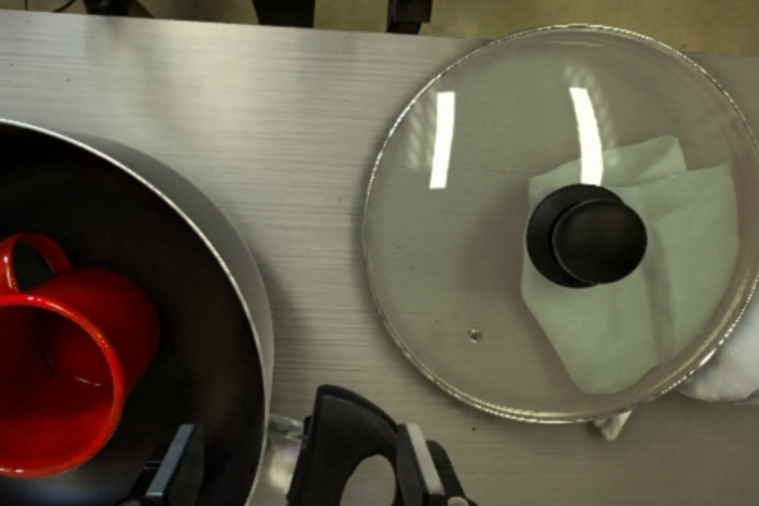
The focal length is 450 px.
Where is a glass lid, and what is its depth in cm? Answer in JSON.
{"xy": [615, 262], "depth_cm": 23.2}
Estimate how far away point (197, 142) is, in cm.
28.2
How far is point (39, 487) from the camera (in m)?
0.29
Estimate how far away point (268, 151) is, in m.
0.28
